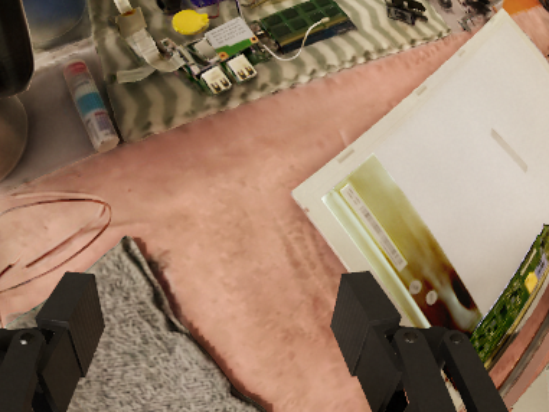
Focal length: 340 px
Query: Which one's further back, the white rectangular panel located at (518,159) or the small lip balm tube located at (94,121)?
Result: The white rectangular panel
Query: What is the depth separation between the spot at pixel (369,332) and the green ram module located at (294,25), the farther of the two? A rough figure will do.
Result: 6 in
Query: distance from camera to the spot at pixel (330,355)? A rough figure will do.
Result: 7 in
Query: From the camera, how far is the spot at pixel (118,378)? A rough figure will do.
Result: 6 in
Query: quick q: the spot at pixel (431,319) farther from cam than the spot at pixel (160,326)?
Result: Yes
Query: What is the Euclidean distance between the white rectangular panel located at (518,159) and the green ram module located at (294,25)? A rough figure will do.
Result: 8 in
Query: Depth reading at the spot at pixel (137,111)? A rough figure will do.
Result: 8 in
